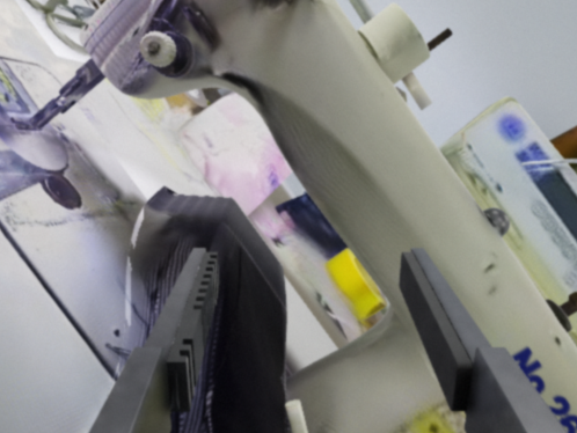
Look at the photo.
I want to know how far the black folded fabric at column 248, row 365 is from the camera.
0.324 metres
Which one's nearer, the point at column 285, row 101 or the olive handled scissors at column 53, row 17?
the point at column 285, row 101
Determine the distance from the cream stick at column 297, row 425 to the white cylinder at column 394, row 49.
0.234 metres
Depth reading at the tension knob at column 160, row 46?
0.296 metres
Of the cream stick at column 297, row 425 and the point at column 546, row 285, which one is farther from the camera?
the point at column 546, row 285
Which object, the point at column 57, row 138 or the white cylinder at column 394, row 49, has more distance to the camera?
the point at column 57, row 138
Judging from the image, how far is the point at column 210, row 347 from the tension knob at column 160, row 46?
0.175 metres
